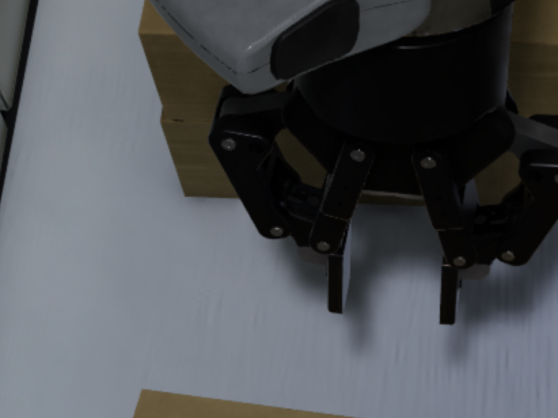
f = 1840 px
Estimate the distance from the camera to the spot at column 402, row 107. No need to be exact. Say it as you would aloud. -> Sixty-one centimetres
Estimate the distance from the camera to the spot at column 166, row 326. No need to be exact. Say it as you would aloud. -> Ninety-seven centimetres
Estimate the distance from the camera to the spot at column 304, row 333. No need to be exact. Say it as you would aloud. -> Ninety-six centimetres
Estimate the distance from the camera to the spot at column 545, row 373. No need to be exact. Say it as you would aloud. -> Ninety-four centimetres
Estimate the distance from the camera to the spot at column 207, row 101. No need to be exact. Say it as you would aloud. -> Ninety-one centimetres
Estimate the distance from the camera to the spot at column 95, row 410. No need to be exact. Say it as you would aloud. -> Ninety-five centimetres
